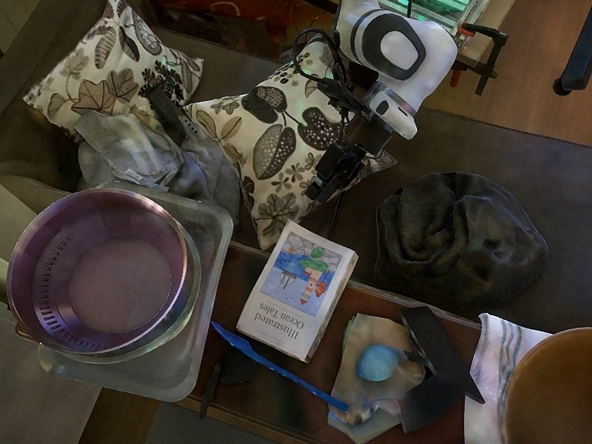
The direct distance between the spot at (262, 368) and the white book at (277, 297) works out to 11.5 cm.
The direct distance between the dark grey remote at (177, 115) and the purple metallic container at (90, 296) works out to 94.8 cm.
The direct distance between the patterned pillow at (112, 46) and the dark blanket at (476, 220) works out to 104.5 cm.
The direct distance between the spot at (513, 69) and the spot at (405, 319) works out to 174.4 cm.
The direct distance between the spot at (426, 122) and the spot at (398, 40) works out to 90.8 cm.
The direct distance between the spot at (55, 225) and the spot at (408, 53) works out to 59.9 cm.
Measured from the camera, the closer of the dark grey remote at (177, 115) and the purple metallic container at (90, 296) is the purple metallic container.
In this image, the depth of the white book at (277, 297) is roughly 102.8 cm.
